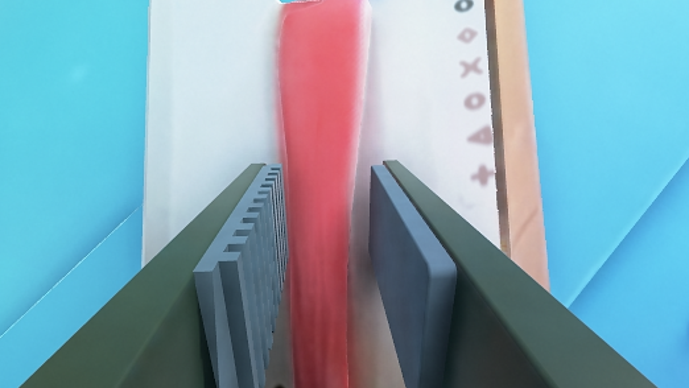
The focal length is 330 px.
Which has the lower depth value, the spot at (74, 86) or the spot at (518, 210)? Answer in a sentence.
The closer one is the spot at (518, 210).
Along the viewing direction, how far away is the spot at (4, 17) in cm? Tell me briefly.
Around 14.0 cm.
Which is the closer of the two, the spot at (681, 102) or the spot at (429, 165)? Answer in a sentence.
It looks like the spot at (429, 165) is nearer.
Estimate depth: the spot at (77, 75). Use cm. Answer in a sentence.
It's roughly 13.7 cm from the lens.
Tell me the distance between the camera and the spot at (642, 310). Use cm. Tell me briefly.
Roughly 13.3 cm.
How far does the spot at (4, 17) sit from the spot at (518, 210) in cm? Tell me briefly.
Around 21.1 cm, point to point.
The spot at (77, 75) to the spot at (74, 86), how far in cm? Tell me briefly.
Just about 0.5 cm.
